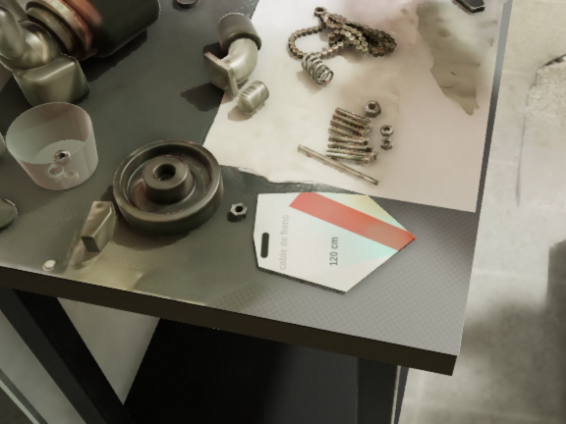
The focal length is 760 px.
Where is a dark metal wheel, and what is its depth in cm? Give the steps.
Location: (156, 205)
Endpoints: (117, 204), (220, 170)
Apparent span = sqrt((220 - 117)**2 + (204 - 170)**2) = 108 px
Physical span ~ 9.4 cm
Depth = focal length * physical span / apparent span = 760 * 9.4 / 108 = 66.1 cm
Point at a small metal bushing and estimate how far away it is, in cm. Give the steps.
Location: (248, 101)
Endpoints: (239, 108), (265, 85)
Apparent span = sqrt((265 - 239)**2 + (108 - 85)**2) = 35 px
Physical span ~ 3.5 cm
Depth = focal length * physical span / apparent span = 760 * 3.5 / 35 = 76.0 cm
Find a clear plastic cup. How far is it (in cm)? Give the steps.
Location: (24, 139)
Endpoints: (43, 104), (59, 190)
Apparent span = sqrt((59 - 43)**2 + (190 - 104)**2) = 87 px
Physical span ~ 8.2 cm
Depth = focal length * physical span / apparent span = 760 * 8.2 / 87 = 71.6 cm
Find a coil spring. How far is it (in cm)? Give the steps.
Location: (316, 62)
Endpoints: (303, 56), (329, 81)
Apparent span = sqrt((329 - 303)**2 + (81 - 56)**2) = 36 px
Physical span ~ 3.7 cm
Depth = focal length * physical span / apparent span = 760 * 3.7 / 36 = 78.1 cm
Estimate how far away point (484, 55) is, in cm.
82.4
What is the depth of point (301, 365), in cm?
124.9
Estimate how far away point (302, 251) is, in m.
0.666
